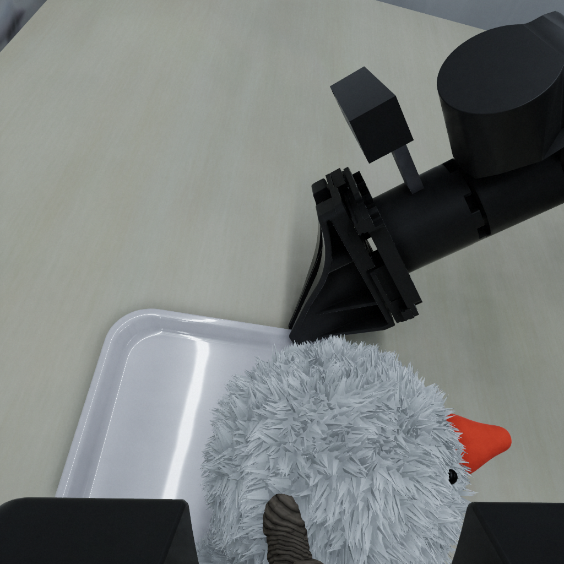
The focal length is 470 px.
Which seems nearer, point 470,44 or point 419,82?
point 470,44

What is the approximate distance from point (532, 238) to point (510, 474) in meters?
0.283

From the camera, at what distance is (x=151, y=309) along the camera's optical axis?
0.352 metres

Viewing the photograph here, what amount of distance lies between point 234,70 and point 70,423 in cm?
47.4

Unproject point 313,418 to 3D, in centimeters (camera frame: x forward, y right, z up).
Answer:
(16.1, 1.1, -4.7)

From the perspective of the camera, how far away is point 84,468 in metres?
0.284

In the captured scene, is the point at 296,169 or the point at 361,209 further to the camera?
the point at 296,169

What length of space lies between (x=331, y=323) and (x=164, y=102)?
1.115 ft

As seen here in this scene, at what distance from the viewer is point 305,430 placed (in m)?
0.159

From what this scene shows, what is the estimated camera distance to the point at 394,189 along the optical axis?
308mm

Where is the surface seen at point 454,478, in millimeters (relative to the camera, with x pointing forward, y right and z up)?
(168, 62, -70)

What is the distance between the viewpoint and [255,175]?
0.487 metres

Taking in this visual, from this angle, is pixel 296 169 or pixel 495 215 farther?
pixel 296 169

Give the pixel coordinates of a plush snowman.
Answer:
[353, 456]

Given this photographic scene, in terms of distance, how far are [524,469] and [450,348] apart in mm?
106

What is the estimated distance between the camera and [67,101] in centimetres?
49.3

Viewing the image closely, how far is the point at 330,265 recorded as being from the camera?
1.000 feet

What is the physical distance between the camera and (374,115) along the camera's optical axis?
233 millimetres
